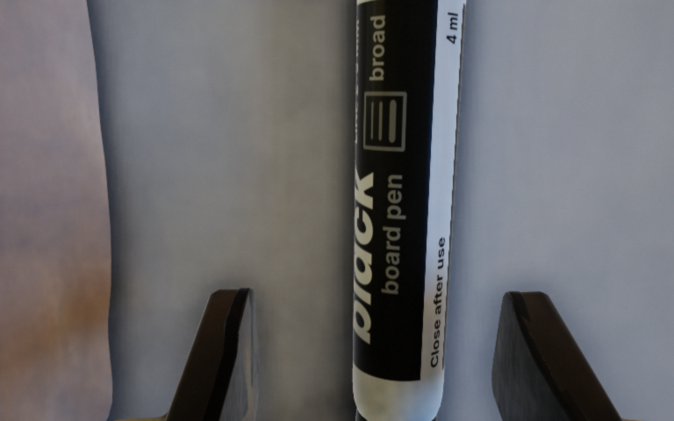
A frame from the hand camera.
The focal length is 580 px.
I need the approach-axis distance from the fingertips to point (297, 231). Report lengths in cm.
about 1.9cm
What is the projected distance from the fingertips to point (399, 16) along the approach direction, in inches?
about 0.5in
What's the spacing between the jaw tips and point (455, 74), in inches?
about 1.8in
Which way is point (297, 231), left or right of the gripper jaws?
left
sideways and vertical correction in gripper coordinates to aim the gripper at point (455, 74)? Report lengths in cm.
right 1.3cm and up 4.2cm
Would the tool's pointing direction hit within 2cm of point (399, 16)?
no
